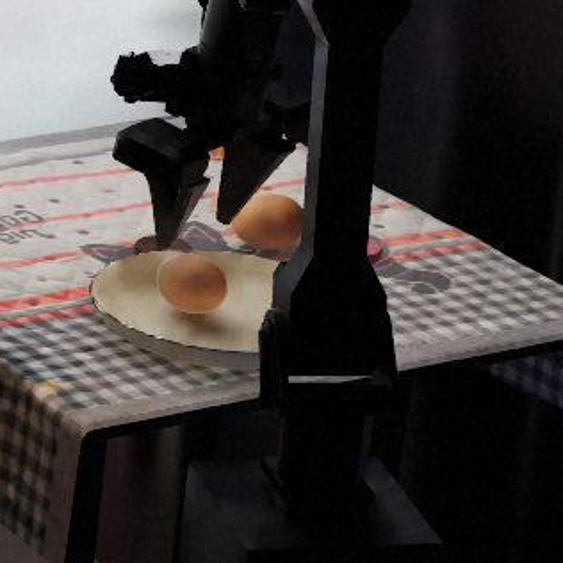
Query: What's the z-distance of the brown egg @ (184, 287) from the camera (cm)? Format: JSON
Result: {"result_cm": 337}
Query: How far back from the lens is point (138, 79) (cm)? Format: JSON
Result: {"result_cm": 332}
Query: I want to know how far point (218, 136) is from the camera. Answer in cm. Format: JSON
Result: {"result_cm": 332}
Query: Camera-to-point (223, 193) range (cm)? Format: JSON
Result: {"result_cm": 341}
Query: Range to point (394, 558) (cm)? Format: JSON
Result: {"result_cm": 308}
